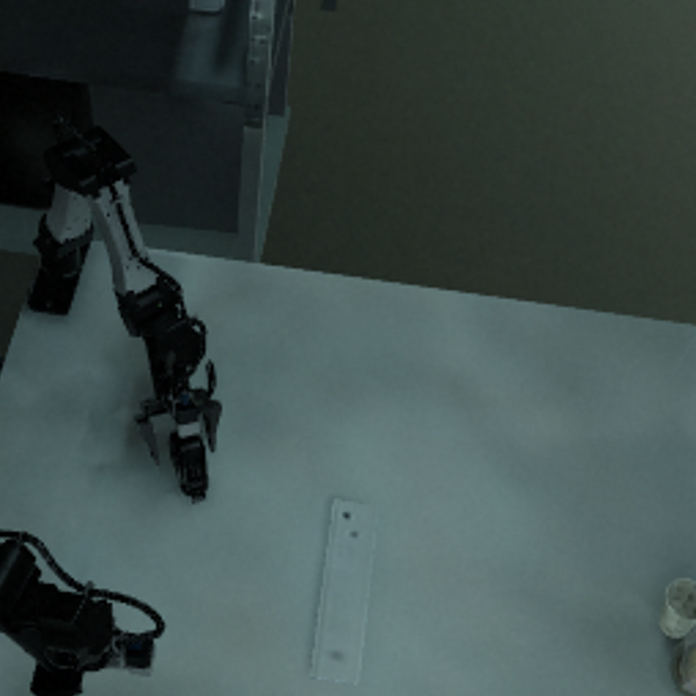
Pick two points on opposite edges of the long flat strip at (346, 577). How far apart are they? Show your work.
Real size ≈ 29.1 cm
Opposite edges: (333, 681), (357, 501)
Apparent size = √((357 − 333)² + (681 − 501)²) = 182 px
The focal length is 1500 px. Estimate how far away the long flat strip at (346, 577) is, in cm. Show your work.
Distance from the camera = focal length × real size / apparent size = 1500 × 29.1 / 182 = 239.8 cm
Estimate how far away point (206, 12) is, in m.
3.131
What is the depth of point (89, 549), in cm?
227.9
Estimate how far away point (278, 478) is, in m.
2.390
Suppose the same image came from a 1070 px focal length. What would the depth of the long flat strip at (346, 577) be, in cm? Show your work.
Distance from the camera = focal length × real size / apparent size = 1070 × 29.1 / 182 = 171.1 cm
